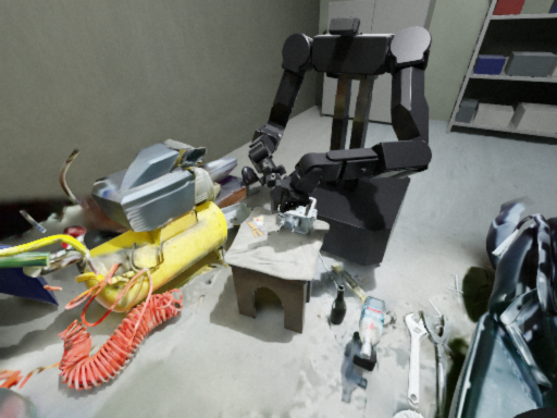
Compare the silver adjustable wrench at (x=415, y=336) with the spot at pixel (x=440, y=409): which one is closer to the camera? spot at pixel (x=440, y=409)
What's the distance from my viewpoint to the dark bottle at (x=337, y=305) (m)? Just the number. 0.939
Taking 0.6 m as the threshold, is the low stool at (x=295, y=296) beyond it from the camera? Yes or no? Yes.
Report the depth value at the spot at pixel (x=510, y=377). Measure in m. Just the number. 0.516
From the camera, how far is the yellow air compressor at (x=159, y=235) (m)? Just the number. 0.959
